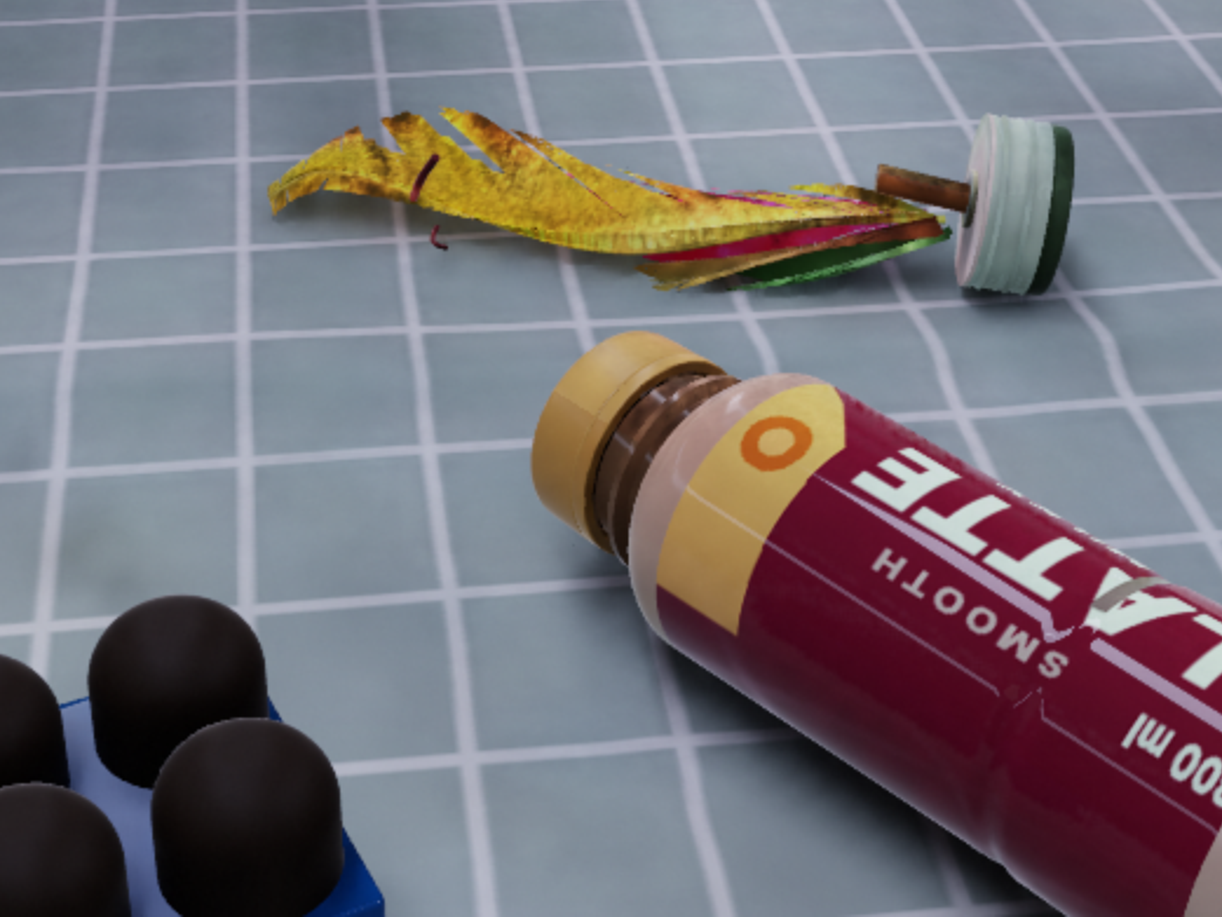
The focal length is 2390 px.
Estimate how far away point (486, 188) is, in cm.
58.1
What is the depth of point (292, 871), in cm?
32.9
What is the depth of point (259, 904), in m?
0.33
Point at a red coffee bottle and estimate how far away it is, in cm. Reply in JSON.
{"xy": [1185, 800], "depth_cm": 34.6}
